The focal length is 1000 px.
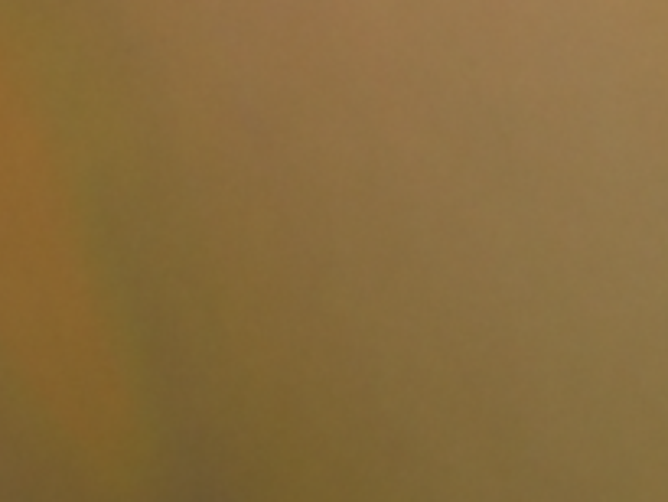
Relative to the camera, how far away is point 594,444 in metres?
0.191

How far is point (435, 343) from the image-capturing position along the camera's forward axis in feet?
0.586

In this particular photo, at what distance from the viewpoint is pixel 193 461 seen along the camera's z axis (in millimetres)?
150

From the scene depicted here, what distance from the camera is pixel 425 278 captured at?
7.12 inches

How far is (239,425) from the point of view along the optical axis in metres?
0.155

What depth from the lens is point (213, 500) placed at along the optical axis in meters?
0.150

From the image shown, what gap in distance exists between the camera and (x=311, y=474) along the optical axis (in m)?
0.160

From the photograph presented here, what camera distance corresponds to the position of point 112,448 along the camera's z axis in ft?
0.473

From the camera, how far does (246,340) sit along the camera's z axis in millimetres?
160
